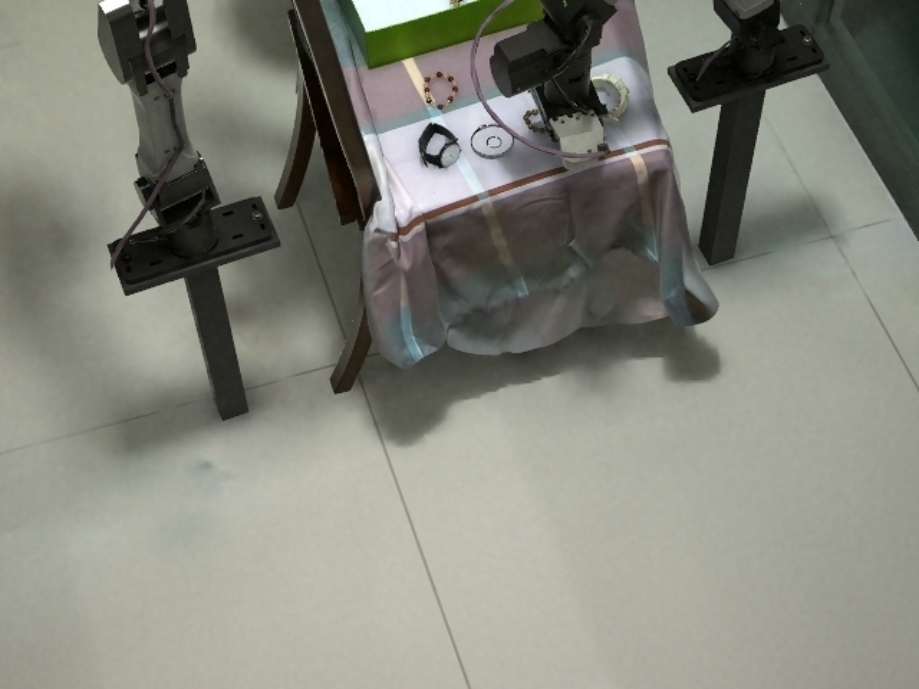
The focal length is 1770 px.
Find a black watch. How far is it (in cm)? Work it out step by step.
Pixel: (442, 160)
Edges: (421, 137), (456, 161)
Apparent size = √((456 − 421)² + (161 − 137)²) = 42 px
Physical size ≈ 5.7 cm
Distance = focal length × physical size / apparent size = 1770 × 5.7 / 42 = 240.2 cm
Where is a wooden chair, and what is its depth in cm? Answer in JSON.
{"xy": [339, 134], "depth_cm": 215.3}
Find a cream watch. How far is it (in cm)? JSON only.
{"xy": [608, 82], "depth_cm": 239.4}
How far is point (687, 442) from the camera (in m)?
2.616
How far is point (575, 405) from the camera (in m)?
2.648
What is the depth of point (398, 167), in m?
2.359
